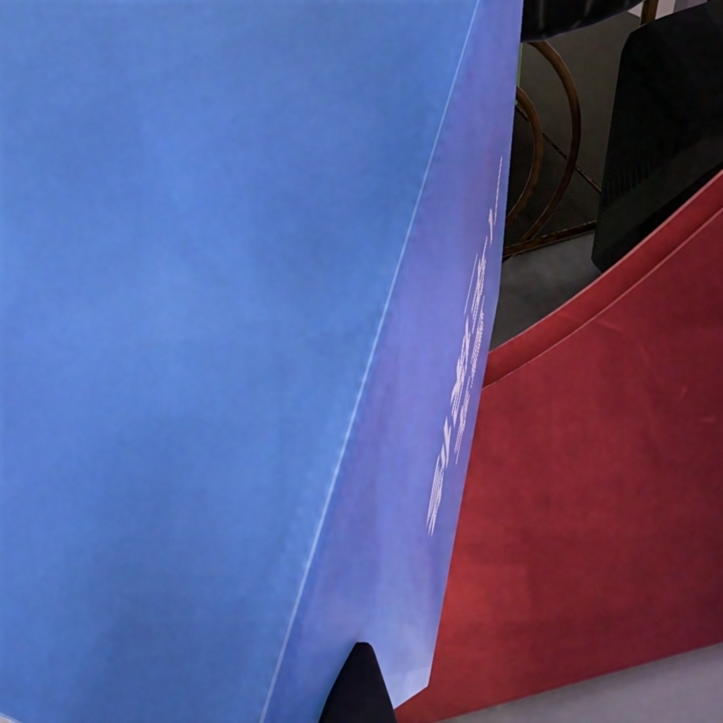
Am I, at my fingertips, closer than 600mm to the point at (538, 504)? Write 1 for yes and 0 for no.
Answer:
1
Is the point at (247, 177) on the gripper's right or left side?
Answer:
Left
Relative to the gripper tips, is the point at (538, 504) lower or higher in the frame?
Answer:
Higher
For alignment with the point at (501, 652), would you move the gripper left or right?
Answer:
Right
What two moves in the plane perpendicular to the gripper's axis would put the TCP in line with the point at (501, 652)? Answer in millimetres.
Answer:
Right 128mm, then down 321mm
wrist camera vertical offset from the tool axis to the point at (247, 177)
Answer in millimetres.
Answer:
Up 89mm
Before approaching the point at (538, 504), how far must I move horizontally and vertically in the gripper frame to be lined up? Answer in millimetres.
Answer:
Right 146mm, then down 169mm
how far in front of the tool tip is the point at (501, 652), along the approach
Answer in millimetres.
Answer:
264mm
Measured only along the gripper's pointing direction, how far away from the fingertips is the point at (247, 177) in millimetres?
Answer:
41mm
